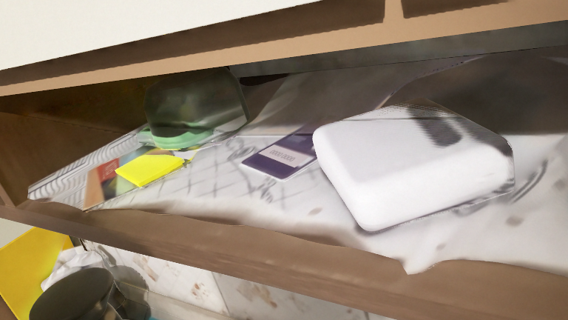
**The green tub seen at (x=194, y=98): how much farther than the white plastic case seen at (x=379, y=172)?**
About 144 millimetres

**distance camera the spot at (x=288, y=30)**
About 126 millimetres

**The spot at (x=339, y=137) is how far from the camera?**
About 214 millimetres

